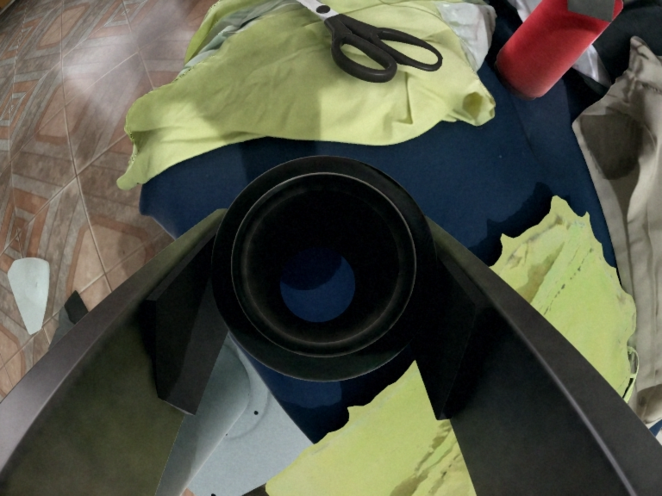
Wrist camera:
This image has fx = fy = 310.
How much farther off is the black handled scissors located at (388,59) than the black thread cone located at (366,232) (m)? 0.10 m.
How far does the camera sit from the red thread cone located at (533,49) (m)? 0.17 m.
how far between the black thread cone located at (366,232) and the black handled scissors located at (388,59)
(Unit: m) 0.16 m.
